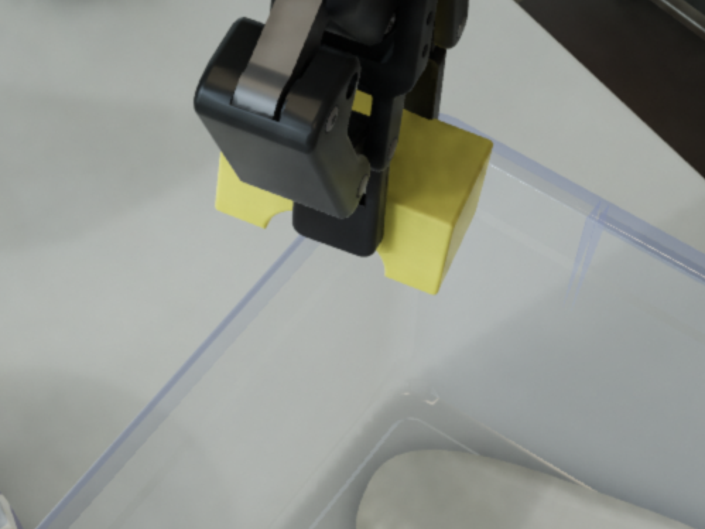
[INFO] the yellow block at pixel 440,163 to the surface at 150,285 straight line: 0.281m.
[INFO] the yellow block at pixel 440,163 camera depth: 0.535m.
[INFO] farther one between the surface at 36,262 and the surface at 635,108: The surface at 635,108.
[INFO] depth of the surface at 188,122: 0.844m.
